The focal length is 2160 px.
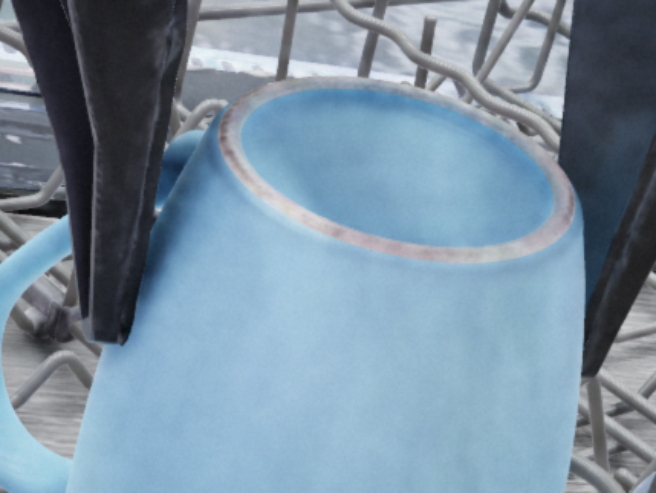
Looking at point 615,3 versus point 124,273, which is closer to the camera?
point 124,273

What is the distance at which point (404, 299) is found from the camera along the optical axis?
0.31m

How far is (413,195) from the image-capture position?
1.075 ft

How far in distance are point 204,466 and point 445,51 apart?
1.708 ft

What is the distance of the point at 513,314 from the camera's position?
1.033 feet

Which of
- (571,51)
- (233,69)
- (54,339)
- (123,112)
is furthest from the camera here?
(233,69)

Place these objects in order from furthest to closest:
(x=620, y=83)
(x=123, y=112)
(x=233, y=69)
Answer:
(x=233, y=69)
(x=620, y=83)
(x=123, y=112)

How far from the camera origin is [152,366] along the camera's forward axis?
327 mm

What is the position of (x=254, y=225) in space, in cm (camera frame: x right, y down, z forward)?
(-1.1, -0.3, 31.2)

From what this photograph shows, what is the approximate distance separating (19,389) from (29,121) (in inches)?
6.72

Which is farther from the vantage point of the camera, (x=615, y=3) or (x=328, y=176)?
(x=615, y=3)

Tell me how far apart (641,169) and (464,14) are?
1.792 ft

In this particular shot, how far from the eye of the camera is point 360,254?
30.7cm

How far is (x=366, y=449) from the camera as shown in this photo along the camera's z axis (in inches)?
12.35

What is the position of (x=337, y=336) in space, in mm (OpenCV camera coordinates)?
(1, 13, 309)

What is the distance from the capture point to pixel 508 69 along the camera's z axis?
82.6 centimetres

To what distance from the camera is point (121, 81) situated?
30.5 cm

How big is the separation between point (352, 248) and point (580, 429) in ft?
0.95

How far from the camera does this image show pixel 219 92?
2.347 feet

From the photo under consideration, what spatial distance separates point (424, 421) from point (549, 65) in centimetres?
54.3

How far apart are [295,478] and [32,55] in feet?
0.27

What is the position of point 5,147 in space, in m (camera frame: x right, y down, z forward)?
(-0.097, -0.030, 0.647)

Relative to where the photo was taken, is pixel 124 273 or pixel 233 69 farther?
pixel 233 69
